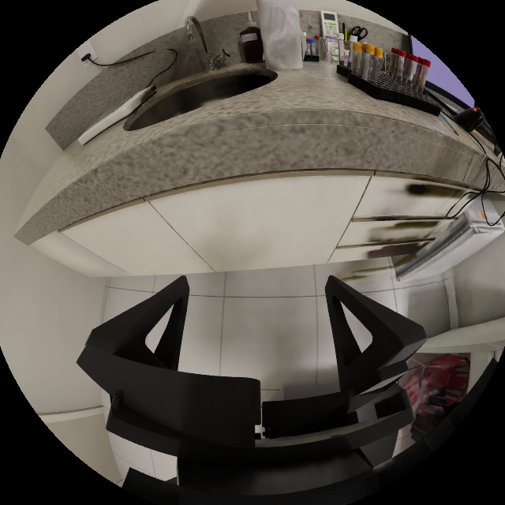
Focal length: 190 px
| TCP approach distance the drawer seen at <357, 228> | 27.4cm |
| closer to gripper tips (point <282, 103>, the black tube rack seen at <387, 93>) | point <282, 103> |
| gripper advance to level with the orange capped tube seen at <364, 76> | 20.9cm |
